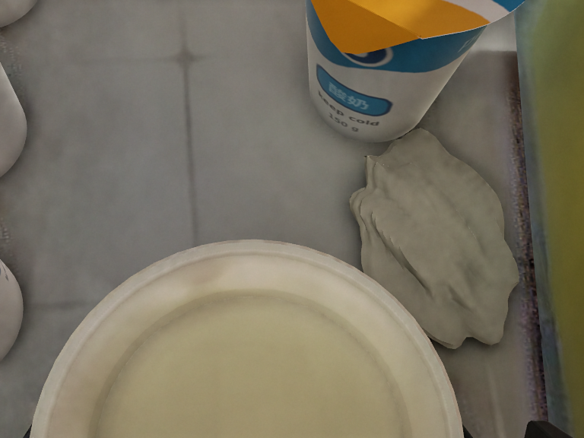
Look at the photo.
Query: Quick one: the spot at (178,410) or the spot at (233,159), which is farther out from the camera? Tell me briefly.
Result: I think the spot at (233,159).
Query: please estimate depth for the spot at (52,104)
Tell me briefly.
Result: 26.1 centimetres.
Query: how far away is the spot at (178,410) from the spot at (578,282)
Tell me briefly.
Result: Just about 13.0 centimetres.
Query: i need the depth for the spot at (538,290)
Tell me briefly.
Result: 22.5 centimetres.
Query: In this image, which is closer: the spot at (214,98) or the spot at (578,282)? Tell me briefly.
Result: That would be the spot at (578,282).
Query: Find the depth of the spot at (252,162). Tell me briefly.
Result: It's roughly 25.7 centimetres from the lens.
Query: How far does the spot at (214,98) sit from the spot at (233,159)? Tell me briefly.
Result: About 2.8 centimetres apart.
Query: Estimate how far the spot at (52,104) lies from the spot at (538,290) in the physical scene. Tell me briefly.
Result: I get 19.5 centimetres.
